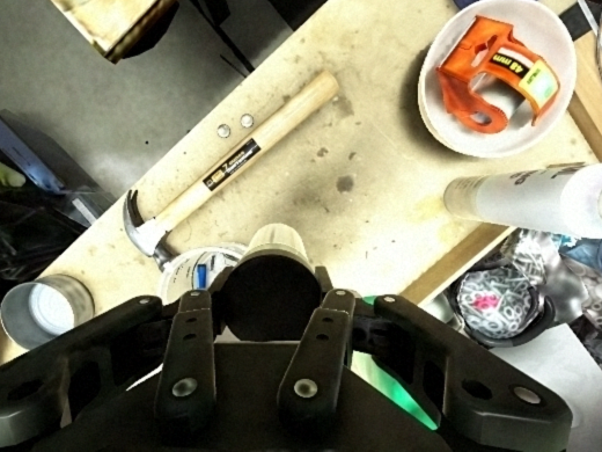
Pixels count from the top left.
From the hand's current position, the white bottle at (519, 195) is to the right.
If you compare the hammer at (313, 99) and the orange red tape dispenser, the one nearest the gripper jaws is the hammer.
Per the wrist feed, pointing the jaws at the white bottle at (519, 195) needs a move up.
